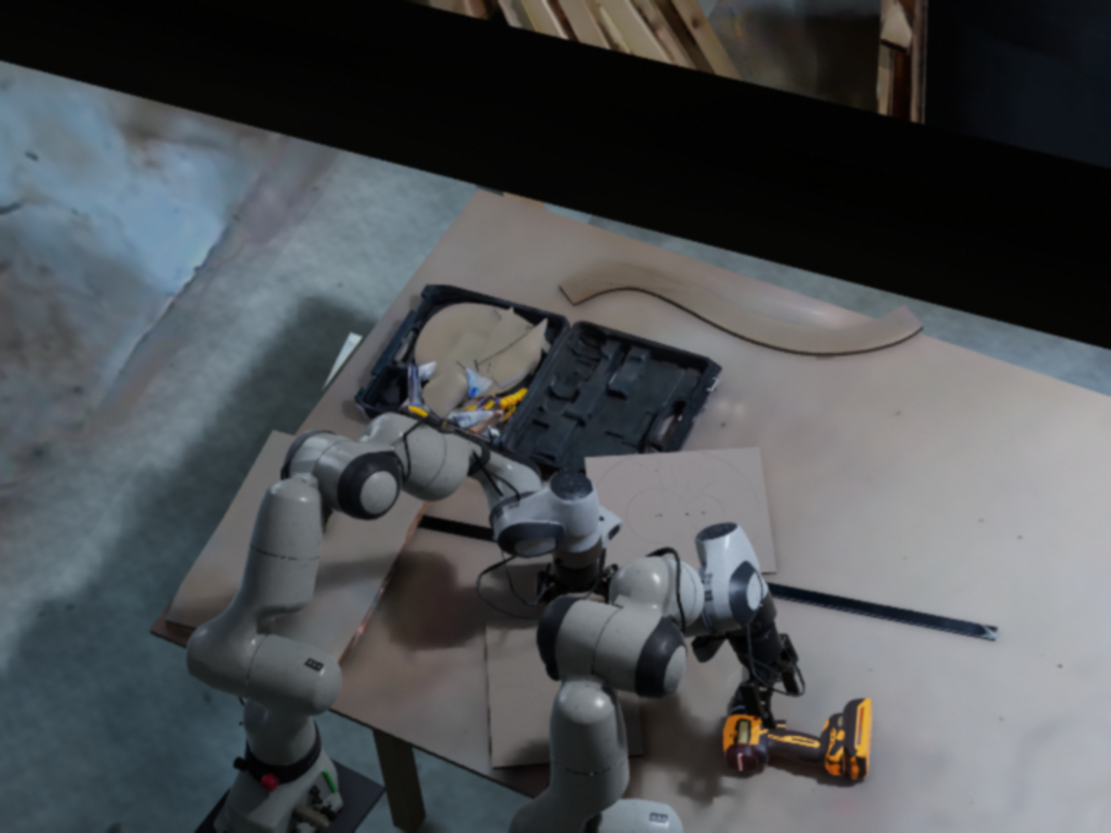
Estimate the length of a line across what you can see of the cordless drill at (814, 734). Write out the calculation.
Real size ≈ 24.2 cm
Opposite edges: (724, 727), (870, 739)
Size in pixels = √((870 - 724)² + (739 - 727)²) = 146 px
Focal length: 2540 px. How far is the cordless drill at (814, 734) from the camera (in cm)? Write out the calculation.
Depth = focal length · real size / size in pixels = 2540 · 24.2 / 146 = 421.0 cm
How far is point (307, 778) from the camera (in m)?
4.12
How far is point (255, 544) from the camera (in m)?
3.90
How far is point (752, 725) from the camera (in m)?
4.21
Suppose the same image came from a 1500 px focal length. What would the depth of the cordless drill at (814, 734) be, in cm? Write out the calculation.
Depth = focal length · real size / size in pixels = 1500 · 24.2 / 146 = 248.6 cm
